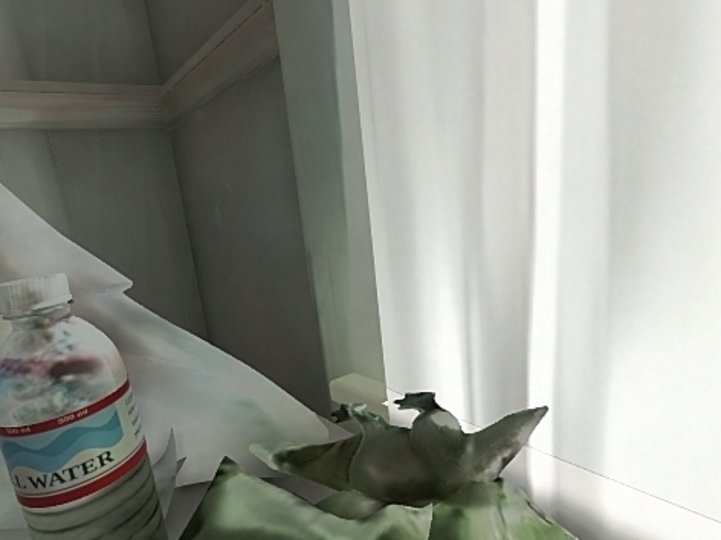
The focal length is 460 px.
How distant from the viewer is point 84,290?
21.7cm

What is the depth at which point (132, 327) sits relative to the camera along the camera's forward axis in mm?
232

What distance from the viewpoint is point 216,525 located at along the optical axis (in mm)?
198

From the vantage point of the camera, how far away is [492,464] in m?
0.247

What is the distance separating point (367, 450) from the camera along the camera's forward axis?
26.9 centimetres

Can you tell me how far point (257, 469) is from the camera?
340 mm

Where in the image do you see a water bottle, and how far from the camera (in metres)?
[42,435], 0.178 metres

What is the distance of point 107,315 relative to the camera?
227 millimetres
